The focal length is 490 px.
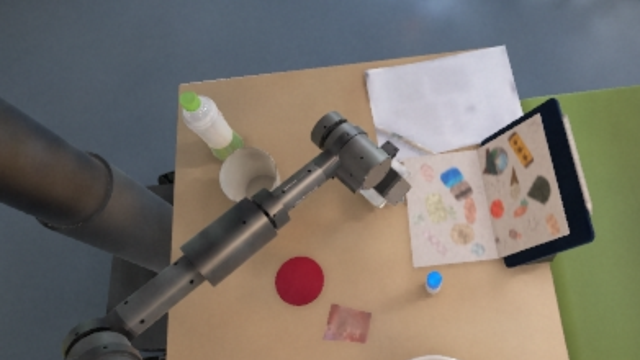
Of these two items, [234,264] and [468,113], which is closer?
[234,264]

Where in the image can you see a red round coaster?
[293, 285]

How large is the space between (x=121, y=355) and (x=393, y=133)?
0.660 m

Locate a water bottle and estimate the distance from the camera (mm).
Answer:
(208, 131), 924 mm

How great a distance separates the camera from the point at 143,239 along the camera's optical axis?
3.443 ft

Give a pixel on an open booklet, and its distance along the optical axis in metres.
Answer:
[514, 197], 0.842 metres

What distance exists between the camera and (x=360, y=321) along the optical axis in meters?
0.865

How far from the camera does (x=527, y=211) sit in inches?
32.00

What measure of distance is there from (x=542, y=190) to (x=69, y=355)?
70.3 centimetres

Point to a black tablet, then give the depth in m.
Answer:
[565,243], 0.745 m

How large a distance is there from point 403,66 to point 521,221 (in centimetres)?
41.8

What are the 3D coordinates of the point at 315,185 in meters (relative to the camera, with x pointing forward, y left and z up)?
(0.598, 0.003, -0.008)

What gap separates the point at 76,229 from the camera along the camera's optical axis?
0.910 metres

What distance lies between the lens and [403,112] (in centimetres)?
100.8

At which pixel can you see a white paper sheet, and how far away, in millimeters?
(465, 108), 985 millimeters

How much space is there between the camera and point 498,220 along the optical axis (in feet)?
2.845

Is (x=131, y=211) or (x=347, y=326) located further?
(x=131, y=211)

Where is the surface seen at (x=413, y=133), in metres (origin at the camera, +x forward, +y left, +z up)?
(0.986, -0.192, 0.093)

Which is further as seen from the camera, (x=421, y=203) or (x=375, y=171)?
(x=421, y=203)

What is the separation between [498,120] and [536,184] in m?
0.200

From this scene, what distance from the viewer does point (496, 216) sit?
872mm

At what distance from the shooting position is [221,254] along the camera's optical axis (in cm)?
54.3

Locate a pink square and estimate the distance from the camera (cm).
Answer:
(344, 318), 87.3 cm
